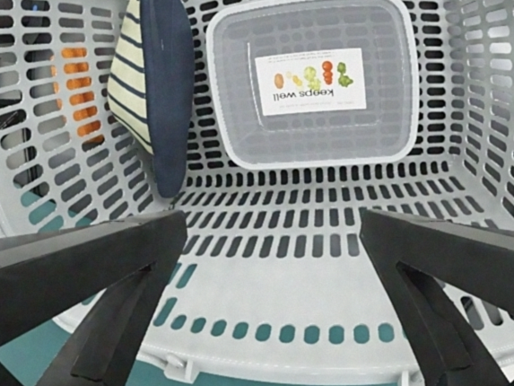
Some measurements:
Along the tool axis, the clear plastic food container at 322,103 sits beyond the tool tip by 166 millimetres.
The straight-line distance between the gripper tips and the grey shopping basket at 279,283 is 140 millimetres.
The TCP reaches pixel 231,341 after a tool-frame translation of 24 millimetres left, 119 millimetres down and 35 millimetres forward.
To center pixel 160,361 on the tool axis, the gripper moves 78 millimetres left and 141 millimetres down.
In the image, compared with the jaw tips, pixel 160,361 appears lower.
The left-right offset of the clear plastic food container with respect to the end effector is 49 millimetres right.
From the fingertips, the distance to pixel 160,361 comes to 163 millimetres.
